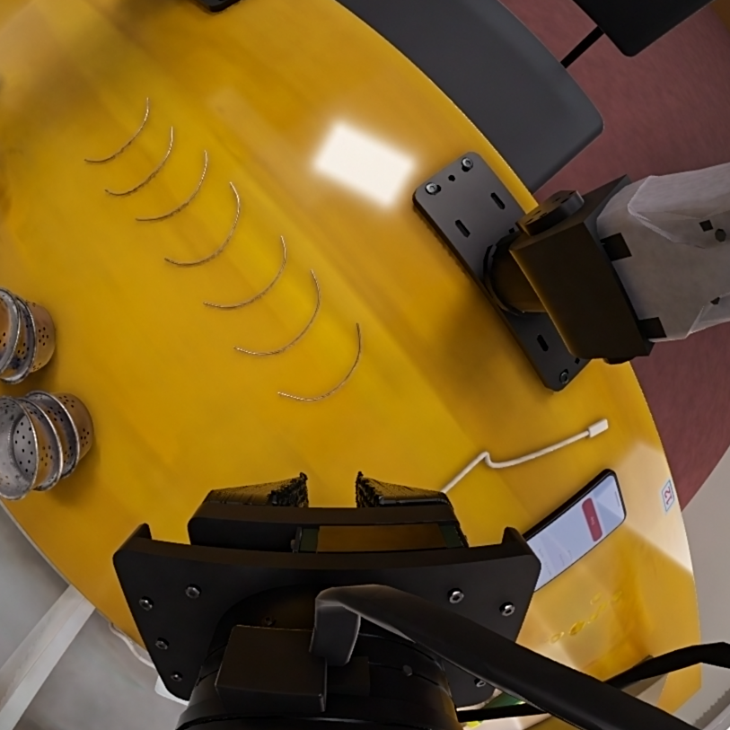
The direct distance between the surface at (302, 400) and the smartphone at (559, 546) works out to 286 millimeters.
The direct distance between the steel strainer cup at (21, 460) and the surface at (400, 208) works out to 357 millimeters.
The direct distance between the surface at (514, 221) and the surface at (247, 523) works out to 280 millimeters.
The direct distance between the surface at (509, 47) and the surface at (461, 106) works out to 220 millimeters.
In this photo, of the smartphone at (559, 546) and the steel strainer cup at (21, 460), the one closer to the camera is the steel strainer cup.
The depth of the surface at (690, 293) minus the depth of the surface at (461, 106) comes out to -442 millimeters.
